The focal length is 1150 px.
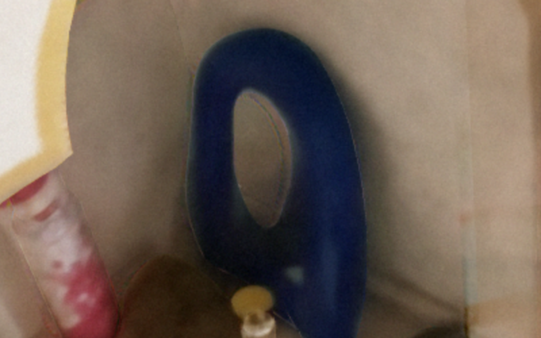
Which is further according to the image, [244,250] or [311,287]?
[244,250]

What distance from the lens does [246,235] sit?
2.483 ft

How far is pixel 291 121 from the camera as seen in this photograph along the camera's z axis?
670 millimetres

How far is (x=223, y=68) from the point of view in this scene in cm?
70.0

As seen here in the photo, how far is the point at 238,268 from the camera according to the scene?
2.538 ft

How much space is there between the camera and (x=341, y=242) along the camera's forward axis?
2.220 feet

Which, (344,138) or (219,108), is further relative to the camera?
(219,108)

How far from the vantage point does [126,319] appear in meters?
0.71

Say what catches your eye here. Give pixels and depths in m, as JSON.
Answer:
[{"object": "small cylindrical container", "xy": [261, 337], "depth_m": 0.714}, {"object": "dark blue ring", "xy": [326, 315], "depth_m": 0.715}, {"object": "spray can", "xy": [96, 317], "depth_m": 0.737}]

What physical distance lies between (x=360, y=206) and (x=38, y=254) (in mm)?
196

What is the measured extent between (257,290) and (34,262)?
14.5cm

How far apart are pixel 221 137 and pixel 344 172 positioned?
0.11 metres

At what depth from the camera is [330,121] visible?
64.7cm

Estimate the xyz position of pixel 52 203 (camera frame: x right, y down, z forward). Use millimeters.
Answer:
(-128, 20, 674)

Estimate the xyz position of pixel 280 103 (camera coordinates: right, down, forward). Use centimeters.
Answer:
(0.6, -3.8, 67.4)

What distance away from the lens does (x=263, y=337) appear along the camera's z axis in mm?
714

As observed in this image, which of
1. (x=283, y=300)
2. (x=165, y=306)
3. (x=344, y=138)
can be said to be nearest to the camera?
(x=344, y=138)

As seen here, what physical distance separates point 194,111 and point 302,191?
4.08 inches
